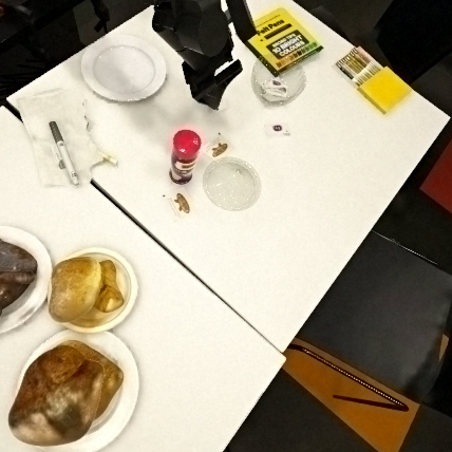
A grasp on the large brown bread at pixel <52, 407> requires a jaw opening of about 110 millimetres.
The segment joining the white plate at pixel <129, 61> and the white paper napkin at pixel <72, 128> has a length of 231 millimetres.
